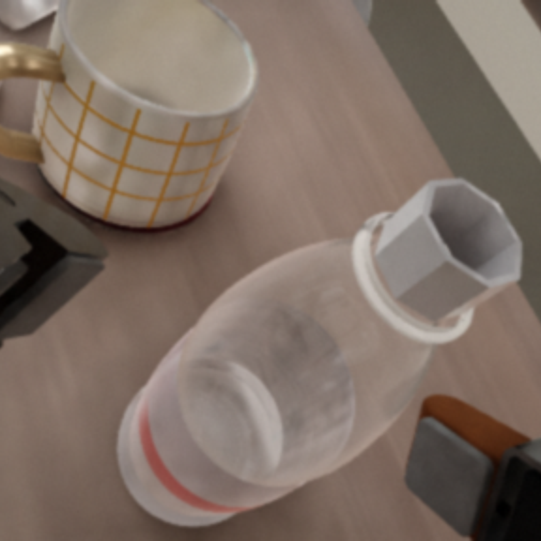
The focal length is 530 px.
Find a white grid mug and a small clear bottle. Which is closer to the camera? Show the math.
White grid mug: at (160, 158), depth ≈ 21.8 cm
Small clear bottle: at (188, 444), depth ≈ 14.5 cm
Depths: 14.5 < 21.8
Closer to the camera: small clear bottle
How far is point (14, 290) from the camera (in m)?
0.12
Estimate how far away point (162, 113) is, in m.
0.20
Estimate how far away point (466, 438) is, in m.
0.14
